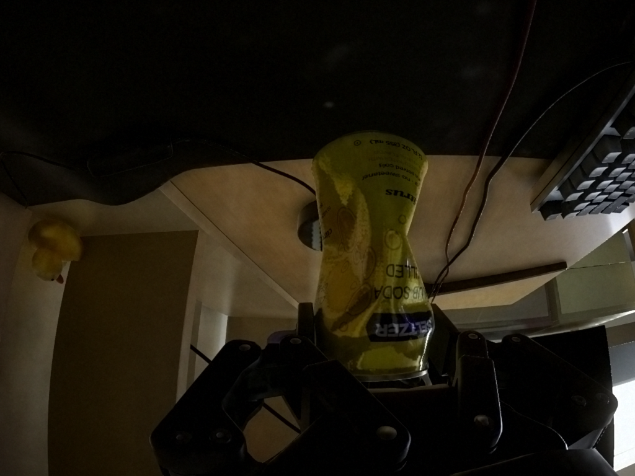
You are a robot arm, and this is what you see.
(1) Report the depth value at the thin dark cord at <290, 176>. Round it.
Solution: Depth: 24 centimetres.
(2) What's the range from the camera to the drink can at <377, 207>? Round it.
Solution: Estimated at 13 centimetres.
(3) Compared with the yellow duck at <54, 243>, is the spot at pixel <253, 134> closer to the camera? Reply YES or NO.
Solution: YES
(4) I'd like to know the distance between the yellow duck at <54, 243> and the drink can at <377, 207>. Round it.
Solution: Looks like 41 centimetres.
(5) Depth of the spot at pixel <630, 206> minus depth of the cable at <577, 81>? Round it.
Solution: by 15 centimetres
